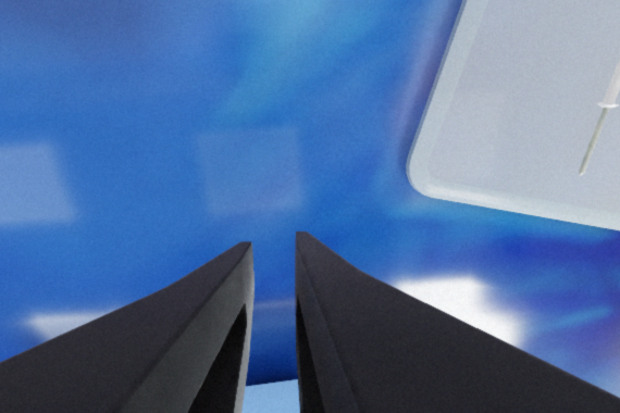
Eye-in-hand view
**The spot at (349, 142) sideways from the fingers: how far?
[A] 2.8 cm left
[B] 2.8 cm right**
[B] 2.8 cm right

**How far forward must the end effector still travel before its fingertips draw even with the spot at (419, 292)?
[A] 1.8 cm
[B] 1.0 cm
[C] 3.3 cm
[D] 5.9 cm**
[D] 5.9 cm

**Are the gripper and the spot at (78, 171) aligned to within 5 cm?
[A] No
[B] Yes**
[A] No

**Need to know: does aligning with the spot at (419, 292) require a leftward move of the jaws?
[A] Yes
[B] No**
[B] No

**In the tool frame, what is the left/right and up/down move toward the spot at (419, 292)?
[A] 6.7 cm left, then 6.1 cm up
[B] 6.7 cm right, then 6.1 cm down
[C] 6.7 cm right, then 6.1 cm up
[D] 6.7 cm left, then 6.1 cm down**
[B] 6.7 cm right, then 6.1 cm down

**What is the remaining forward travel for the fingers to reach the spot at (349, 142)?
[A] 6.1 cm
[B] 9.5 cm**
[A] 6.1 cm

